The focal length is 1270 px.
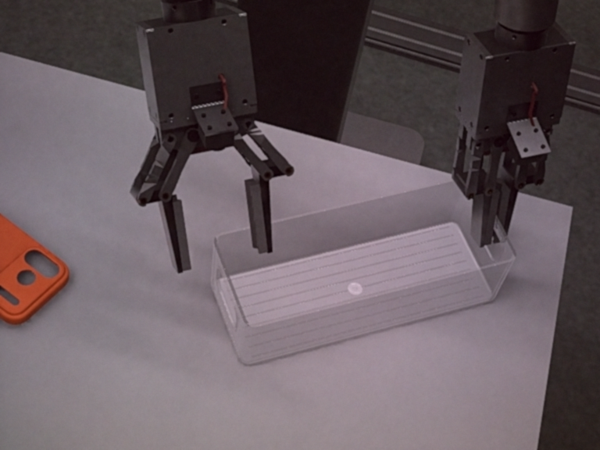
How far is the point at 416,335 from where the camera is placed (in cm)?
115.7

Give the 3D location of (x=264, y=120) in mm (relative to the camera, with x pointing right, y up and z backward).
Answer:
(-48, 141, -1716)

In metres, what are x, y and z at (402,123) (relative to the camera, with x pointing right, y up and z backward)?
(0.174, 0.172, -2.160)

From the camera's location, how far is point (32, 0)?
2.214 metres

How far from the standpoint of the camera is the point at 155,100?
0.994 metres

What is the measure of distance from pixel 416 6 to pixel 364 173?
1132 millimetres

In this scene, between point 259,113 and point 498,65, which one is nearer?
point 498,65

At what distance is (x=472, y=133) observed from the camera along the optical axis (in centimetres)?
106.5

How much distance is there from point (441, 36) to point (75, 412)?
136.0cm

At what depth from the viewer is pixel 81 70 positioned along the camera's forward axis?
2.138 meters

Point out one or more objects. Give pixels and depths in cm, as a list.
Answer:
- orange phone case [29, 302]: 111.0 cm
- clear plastic tray [302, 277]: 117.0 cm

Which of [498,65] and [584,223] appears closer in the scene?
[498,65]

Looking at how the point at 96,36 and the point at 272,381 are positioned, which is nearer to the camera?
the point at 272,381

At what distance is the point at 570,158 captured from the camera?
2163 millimetres

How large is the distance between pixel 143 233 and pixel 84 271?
67mm

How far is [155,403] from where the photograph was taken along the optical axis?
1086 mm

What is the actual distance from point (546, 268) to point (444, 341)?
137mm

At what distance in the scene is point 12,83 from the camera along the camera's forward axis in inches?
49.77
